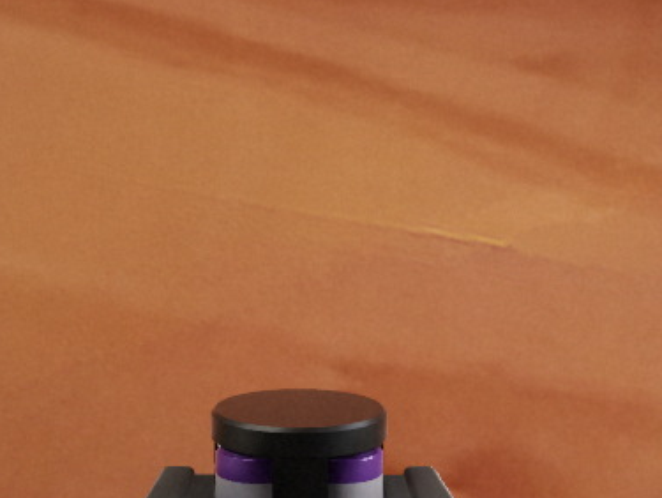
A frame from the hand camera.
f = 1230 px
[INFO] pixel (615, 34) depth from viewpoint: 234 mm
[INFO] pixel (609, 497) → the purple black cylinder at (274, 475) length: 114 mm
[INFO] the purple black cylinder at (274, 475) camera range: 142 mm
[INFO] camera range to pixel (355, 221): 236 mm
[INFO] pixel (50, 101) distance from lens: 237 mm
[INFO] viewer distance to pixel (609, 497): 237 mm
[INFO] depth to pixel (180, 11): 236 mm
